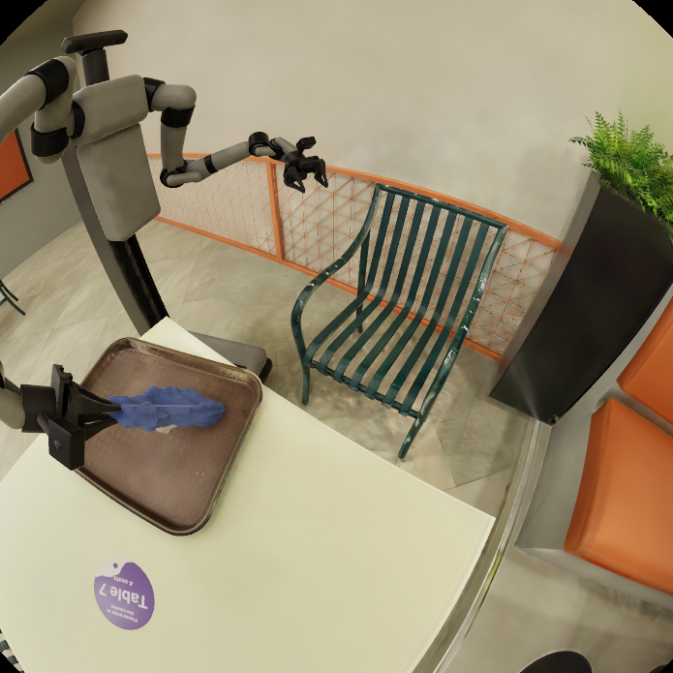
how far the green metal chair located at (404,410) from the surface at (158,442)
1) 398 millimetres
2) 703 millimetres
2)
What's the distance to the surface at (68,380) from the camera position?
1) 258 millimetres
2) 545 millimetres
1)
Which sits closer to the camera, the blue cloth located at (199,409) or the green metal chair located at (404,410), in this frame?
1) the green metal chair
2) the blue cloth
2)
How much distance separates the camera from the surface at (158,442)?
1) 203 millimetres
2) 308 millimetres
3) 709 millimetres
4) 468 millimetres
4)
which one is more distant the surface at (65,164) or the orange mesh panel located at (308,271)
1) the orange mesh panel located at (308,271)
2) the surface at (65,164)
1)
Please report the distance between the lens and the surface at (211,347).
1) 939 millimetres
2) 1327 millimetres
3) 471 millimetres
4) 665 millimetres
2)
